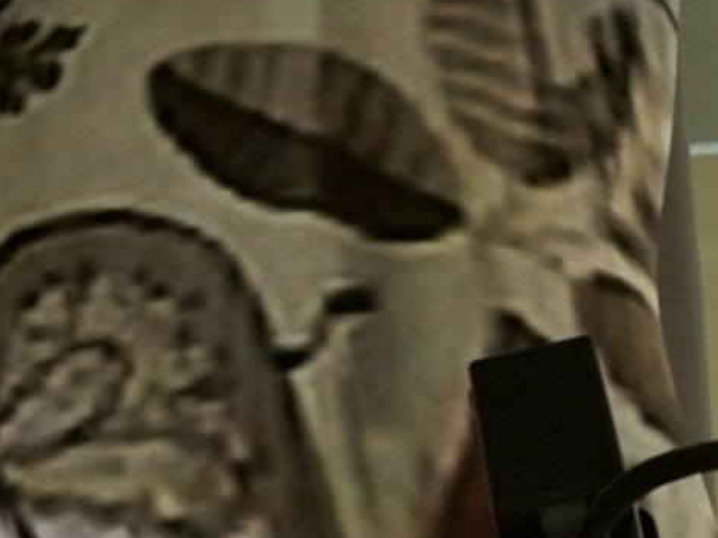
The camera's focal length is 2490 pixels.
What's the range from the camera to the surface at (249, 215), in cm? 64.3 cm
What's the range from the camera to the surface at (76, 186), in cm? 66.0 cm
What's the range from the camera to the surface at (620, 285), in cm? 64.6 cm
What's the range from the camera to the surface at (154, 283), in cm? 63.8 cm
